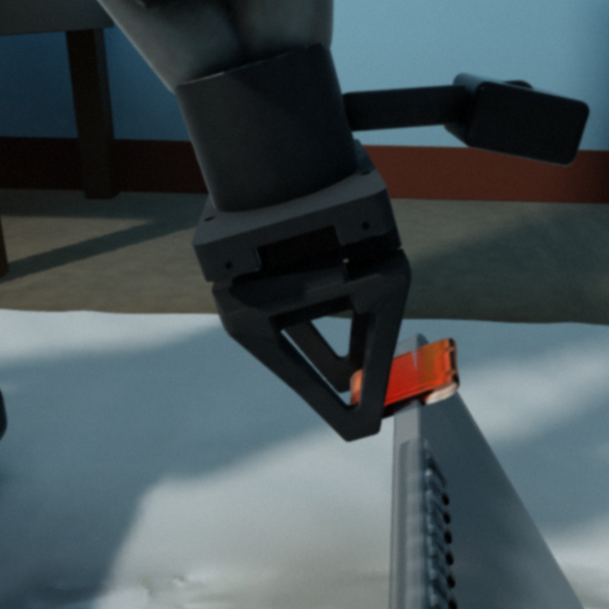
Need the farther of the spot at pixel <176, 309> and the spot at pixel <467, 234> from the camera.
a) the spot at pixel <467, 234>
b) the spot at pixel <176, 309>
a
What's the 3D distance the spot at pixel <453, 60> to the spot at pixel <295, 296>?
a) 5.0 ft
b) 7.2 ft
a
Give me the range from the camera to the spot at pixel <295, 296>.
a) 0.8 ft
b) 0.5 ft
a
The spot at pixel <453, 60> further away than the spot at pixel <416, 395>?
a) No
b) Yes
b
